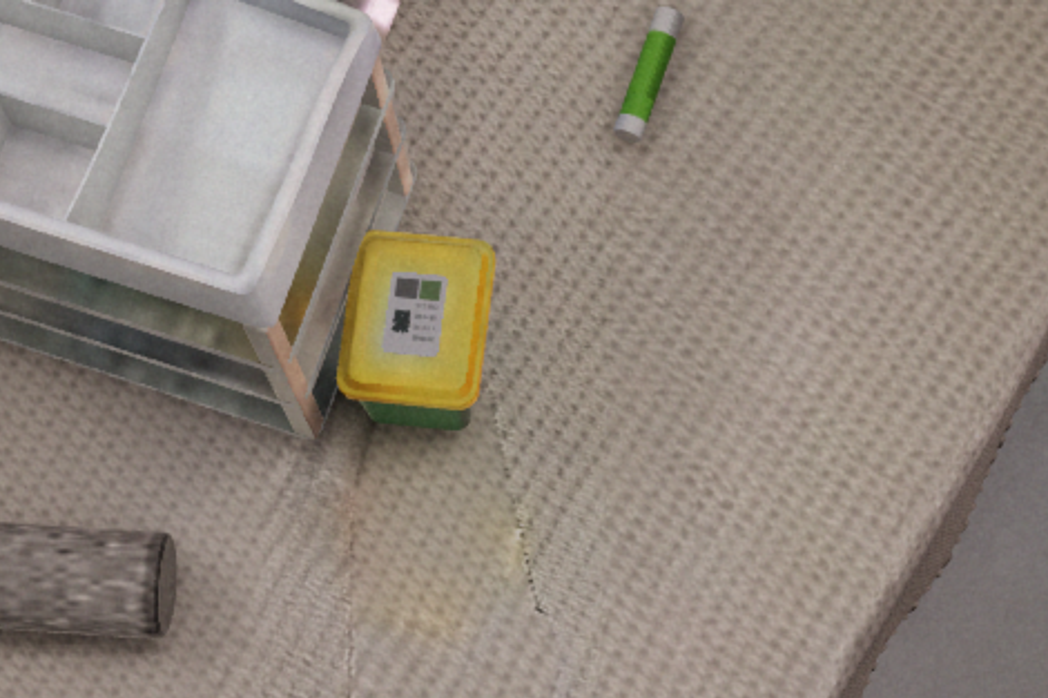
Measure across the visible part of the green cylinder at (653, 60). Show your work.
Real size ≈ 4.9 cm
Edges: (642, 93), (672, 8)
Size in the image = sqrt((672 - 642)^2 + (93 - 8)^2) = 90 px
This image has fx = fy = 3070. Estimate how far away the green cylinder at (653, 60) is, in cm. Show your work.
Distance from the camera = focal length * real size / size in the image = 3070 * 4.9 / 90 = 167.1 cm
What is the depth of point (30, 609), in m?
1.53
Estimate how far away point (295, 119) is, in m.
1.42
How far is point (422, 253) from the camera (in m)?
1.52
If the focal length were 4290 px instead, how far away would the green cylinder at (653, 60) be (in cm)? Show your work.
Distance from the camera = focal length * real size / size in the image = 4290 * 4.9 / 90 = 233.6 cm
